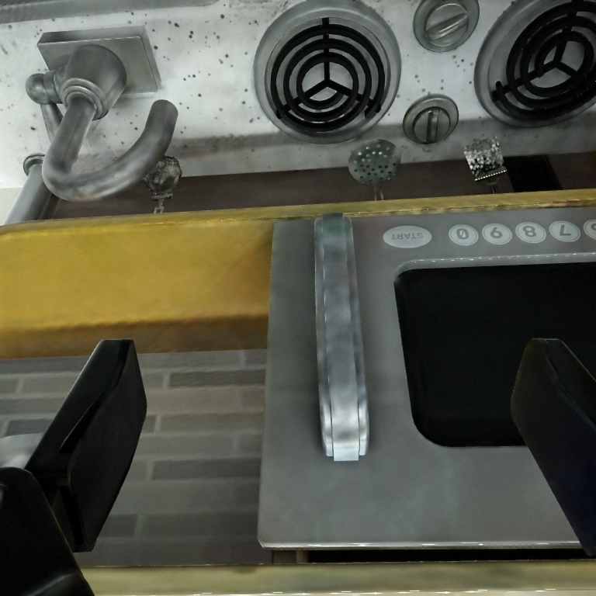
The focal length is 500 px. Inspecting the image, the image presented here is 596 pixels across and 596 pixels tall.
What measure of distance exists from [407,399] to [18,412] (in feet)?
0.969

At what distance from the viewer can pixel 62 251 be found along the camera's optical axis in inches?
11.46

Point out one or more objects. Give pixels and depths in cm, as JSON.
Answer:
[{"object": "hob knob", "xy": [451, 15], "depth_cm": 40.8}, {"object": "tap spout", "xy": [155, 143], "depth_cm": 32.7}, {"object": "tap lever", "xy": [49, 98], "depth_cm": 42.4}]

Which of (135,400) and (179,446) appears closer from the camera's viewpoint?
(135,400)

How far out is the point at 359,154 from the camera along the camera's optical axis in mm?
528

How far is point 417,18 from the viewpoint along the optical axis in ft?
1.373

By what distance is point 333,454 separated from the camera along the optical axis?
0.599 ft

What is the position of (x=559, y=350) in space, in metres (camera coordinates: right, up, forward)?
(0.053, -0.011, 0.102)

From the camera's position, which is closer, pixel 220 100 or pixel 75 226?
pixel 75 226

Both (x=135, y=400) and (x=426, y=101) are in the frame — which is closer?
(x=135, y=400)

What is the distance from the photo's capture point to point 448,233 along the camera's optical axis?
255 mm

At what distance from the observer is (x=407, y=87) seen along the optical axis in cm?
46.9

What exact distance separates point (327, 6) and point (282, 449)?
1.198ft

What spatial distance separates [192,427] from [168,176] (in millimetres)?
239

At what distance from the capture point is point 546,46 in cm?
42.5

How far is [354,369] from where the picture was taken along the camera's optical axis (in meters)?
0.176

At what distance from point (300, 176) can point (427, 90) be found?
15.2cm

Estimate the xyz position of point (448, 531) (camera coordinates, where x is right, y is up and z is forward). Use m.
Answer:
(0.051, -0.080, 0.170)
